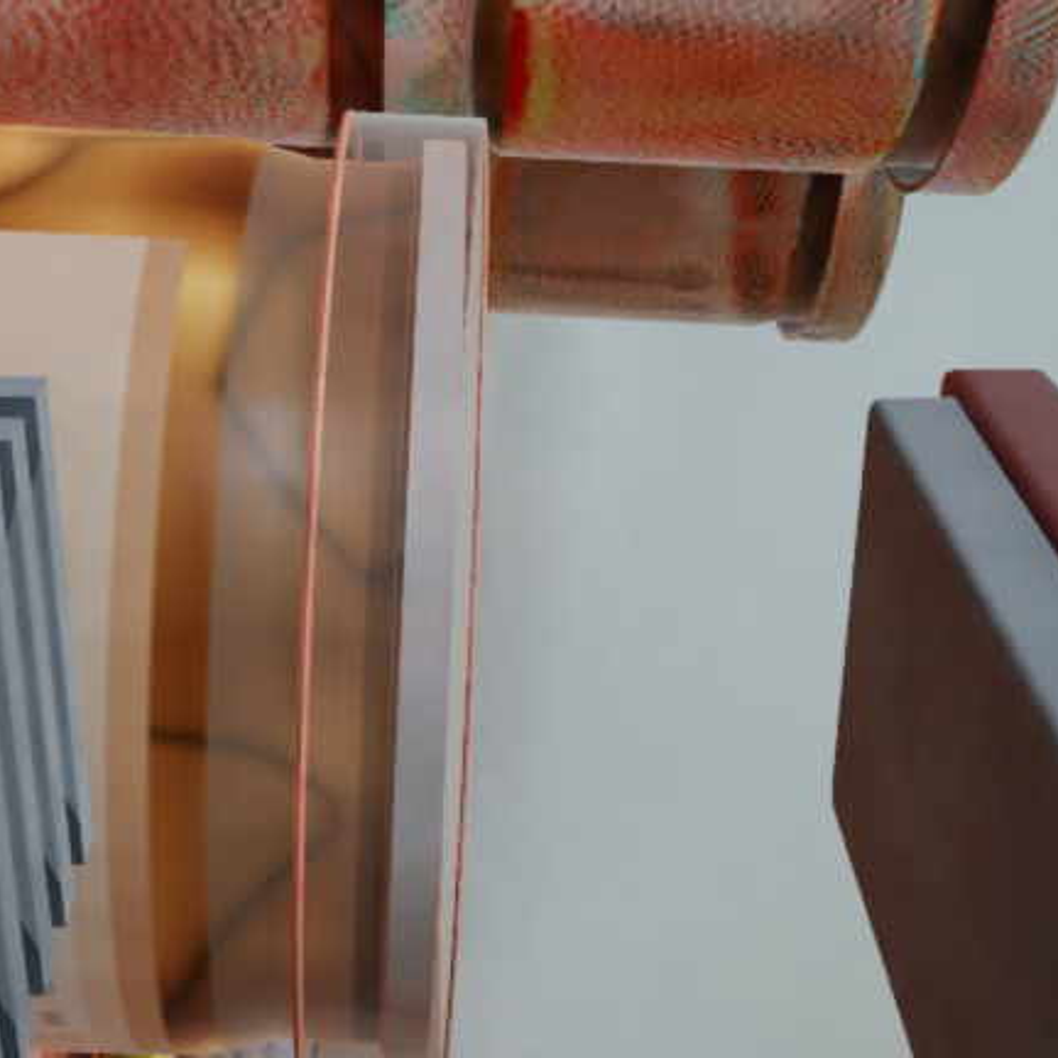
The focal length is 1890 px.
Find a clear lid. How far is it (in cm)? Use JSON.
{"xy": [388, 966], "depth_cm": 13.9}
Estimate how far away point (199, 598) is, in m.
0.133
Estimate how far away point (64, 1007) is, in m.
0.147
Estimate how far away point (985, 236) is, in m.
0.657
